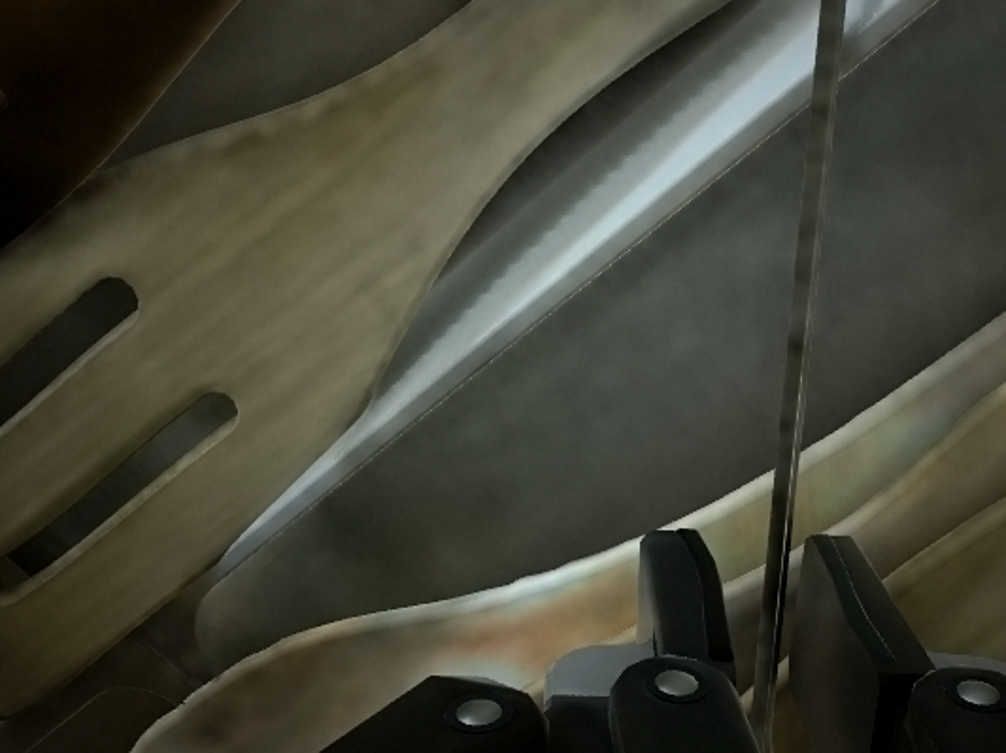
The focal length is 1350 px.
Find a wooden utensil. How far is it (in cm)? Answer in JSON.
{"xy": [274, 231], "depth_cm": 19.1}
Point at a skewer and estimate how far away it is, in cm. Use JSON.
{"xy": [789, 427], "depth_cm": 16.4}
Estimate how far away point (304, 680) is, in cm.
21.1
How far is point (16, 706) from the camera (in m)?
0.215
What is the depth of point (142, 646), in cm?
21.8
